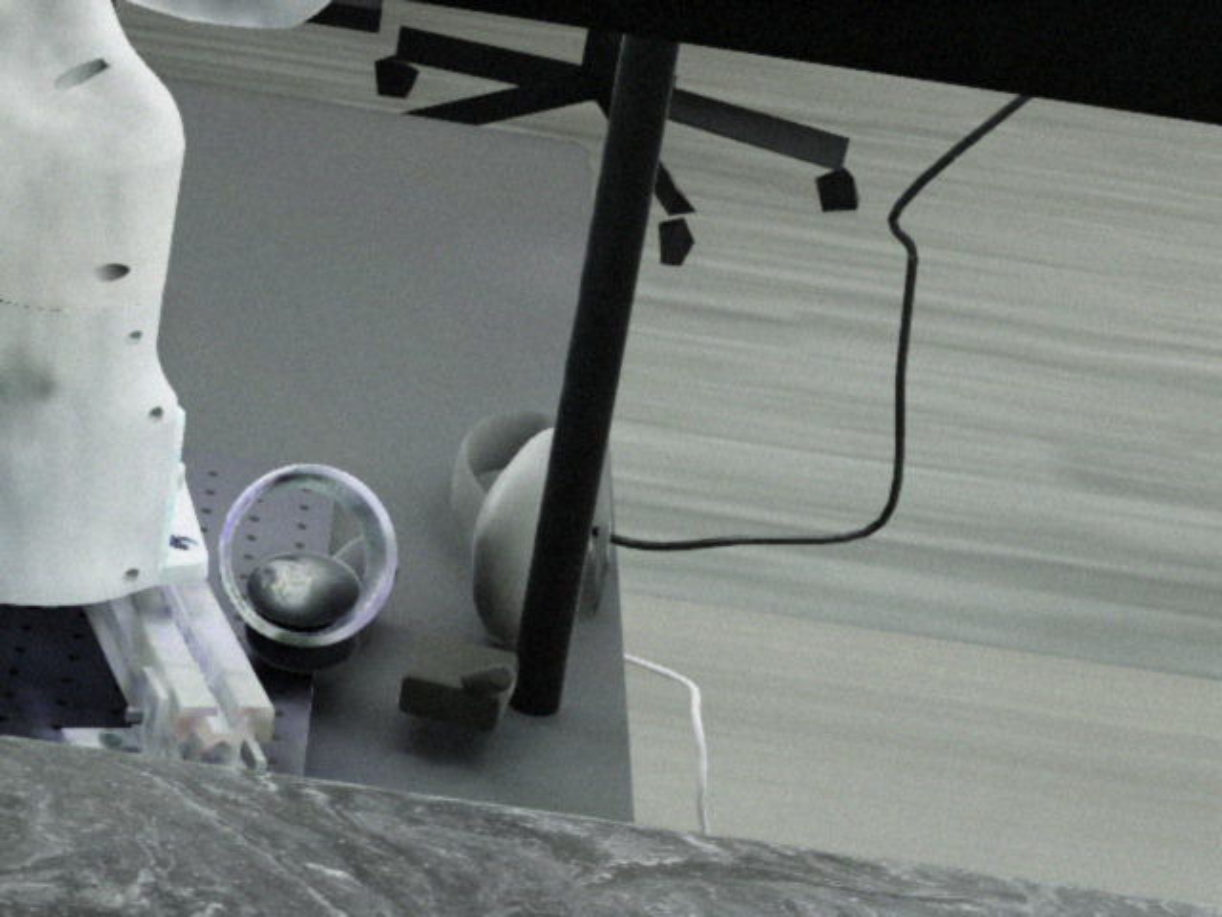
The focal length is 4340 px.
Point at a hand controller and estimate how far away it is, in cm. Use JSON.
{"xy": [310, 606], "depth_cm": 206.8}
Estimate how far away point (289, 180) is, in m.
2.837
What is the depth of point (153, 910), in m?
1.622
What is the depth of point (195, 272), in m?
2.644
